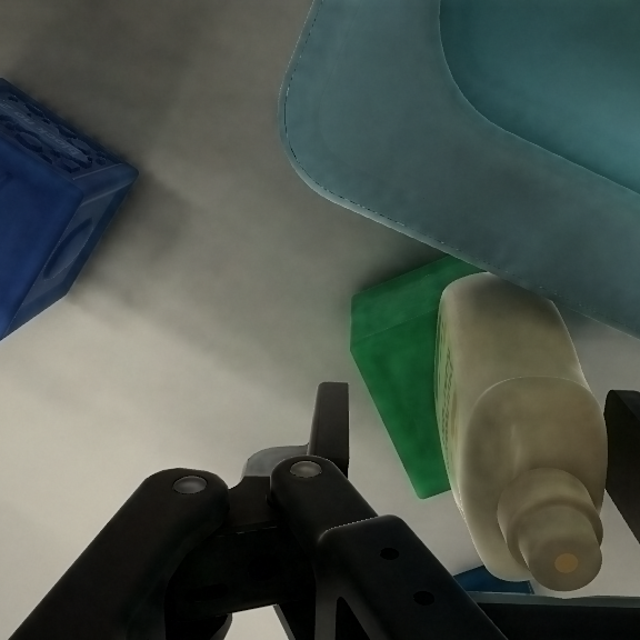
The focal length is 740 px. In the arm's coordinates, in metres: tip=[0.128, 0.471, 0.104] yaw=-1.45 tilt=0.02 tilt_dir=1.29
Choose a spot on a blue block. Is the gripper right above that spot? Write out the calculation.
Blue block: pixel (21, 193)
Spot straight below the gripper: (451, 354)
Gap right in the image ≈ -0.119 m
Gap up in the image ≈ 0.042 m
Image right, in the arm's axes = (cos(yaw), sin(yaw)) = (cos(-1.45), sin(-1.45)) = (0.121, -0.993)
Image up, in the arm's axes = (-sin(yaw), cos(yaw)) = (0.993, 0.121)
Move = gap right * image right + gap up * image up = -0.119 * (0.121, -0.993) + 0.042 * (0.993, 0.121) = (0.027, 0.123) m
New position = tip + move = (0.128, 0.471) + (0.027, 0.123) = (0.155, 0.594) m
Distance to move = sqrt(0.027^2 + 0.123^2) = 0.126 m
Lined up (within 0.02 m)? 0.126 >= 0.02, so no
